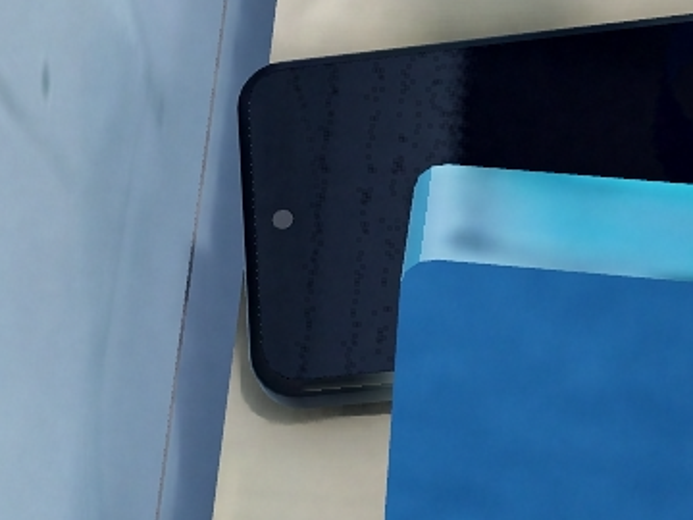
The estimated depth of pixel 543,108 from the camera is 320 mm.
The estimated depth of pixel 478,85 from the camera is 324 mm.
The estimated depth of pixel 486,368 from the camera is 155 mm.
The estimated depth of pixel 318,420 from the camera is 315 mm.
The estimated depth of pixel 422,201 from the camera is 156 mm.
The estimated depth of pixel 266,172 from the camera is 322 mm.
